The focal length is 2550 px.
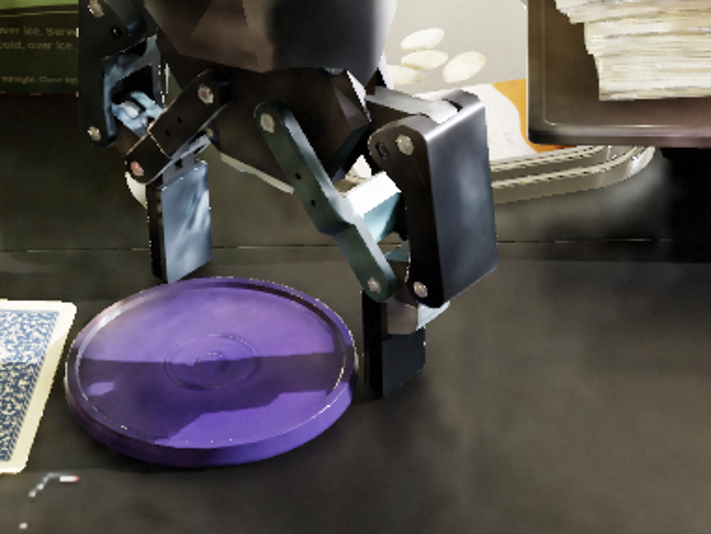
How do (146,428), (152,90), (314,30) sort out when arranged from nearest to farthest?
1. (314,30)
2. (146,428)
3. (152,90)

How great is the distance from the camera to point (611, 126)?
2.733 feet

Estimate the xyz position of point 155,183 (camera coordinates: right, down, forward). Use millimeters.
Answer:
(-64, -26, 812)

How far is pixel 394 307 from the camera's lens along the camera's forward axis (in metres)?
0.760

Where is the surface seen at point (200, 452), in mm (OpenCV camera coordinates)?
(-46, 55, 751)

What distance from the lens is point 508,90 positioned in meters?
0.924

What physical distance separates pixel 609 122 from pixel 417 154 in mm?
140

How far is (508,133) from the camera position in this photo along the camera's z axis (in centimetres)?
89.9

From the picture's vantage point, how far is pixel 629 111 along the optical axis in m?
0.842

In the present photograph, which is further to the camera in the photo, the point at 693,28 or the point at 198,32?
the point at 693,28

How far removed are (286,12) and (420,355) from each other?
132mm

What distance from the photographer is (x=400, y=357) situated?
779 mm

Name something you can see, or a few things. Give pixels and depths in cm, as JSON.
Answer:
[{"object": "purple lid", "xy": [267, 389], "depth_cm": 77.6}]

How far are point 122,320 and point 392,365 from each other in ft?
0.301

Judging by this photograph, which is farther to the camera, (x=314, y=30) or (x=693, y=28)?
(x=693, y=28)

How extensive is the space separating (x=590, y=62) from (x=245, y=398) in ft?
0.604

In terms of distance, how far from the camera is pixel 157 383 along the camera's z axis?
780 mm

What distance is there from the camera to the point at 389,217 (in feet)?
2.505
